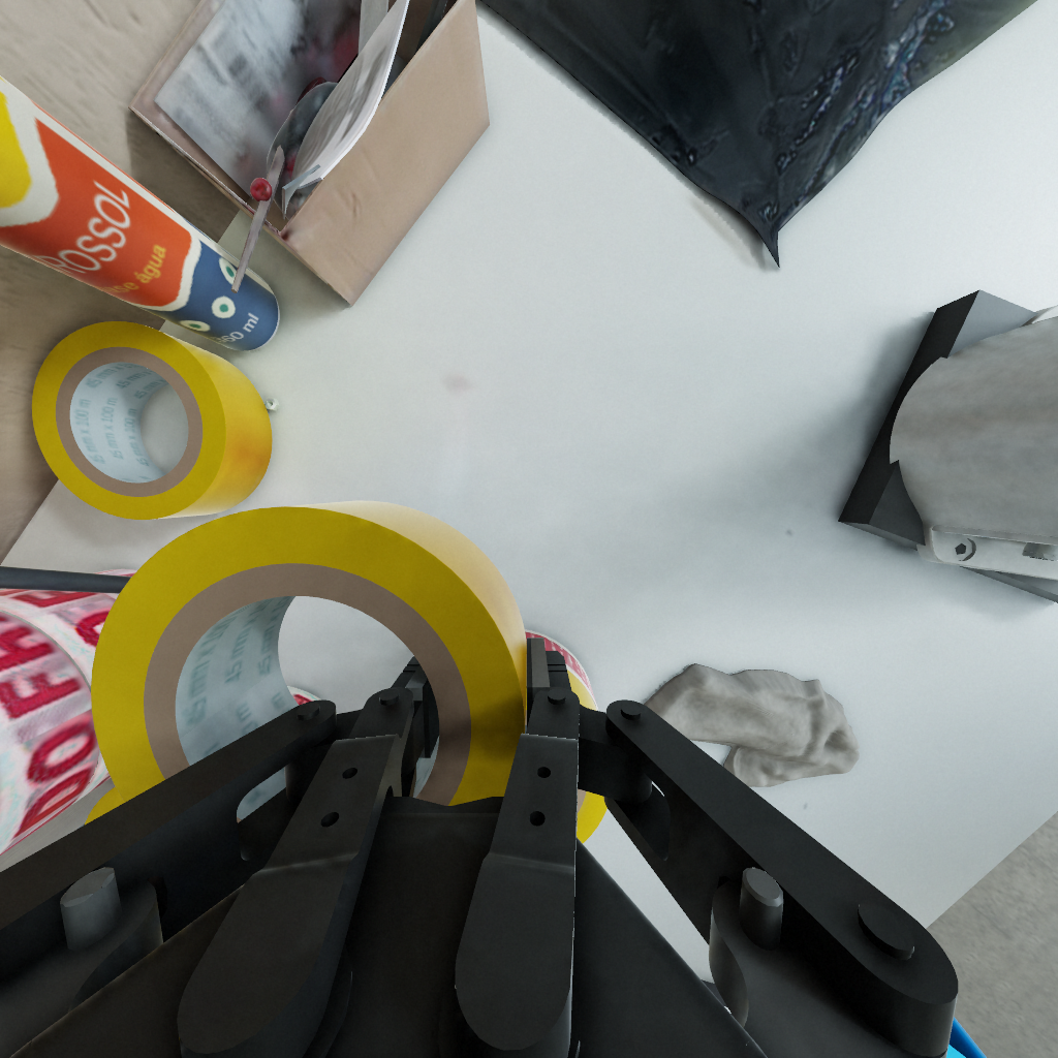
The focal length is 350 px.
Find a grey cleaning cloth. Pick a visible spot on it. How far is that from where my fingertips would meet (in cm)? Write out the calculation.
Where the fingertips would meet: pixel (489, 671), depth: about 13.2 cm
Grey cleaning cloth: pixel (774, 724), depth: about 28.0 cm
Ahead = object depth - fingertip depth = 28.0 - 13.2 = 14.8 cm
Right of the fingertips: about 21.1 cm
Down from the fingertips: about 10.3 cm
Total distance = sqrt(ahead^2 + right^2 + down^2) = sqrt(14.8^2 + 21.1^2 + 10.3^2) = 27.8 cm
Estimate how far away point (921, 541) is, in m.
0.258
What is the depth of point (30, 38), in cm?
15.5
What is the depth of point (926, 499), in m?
0.246
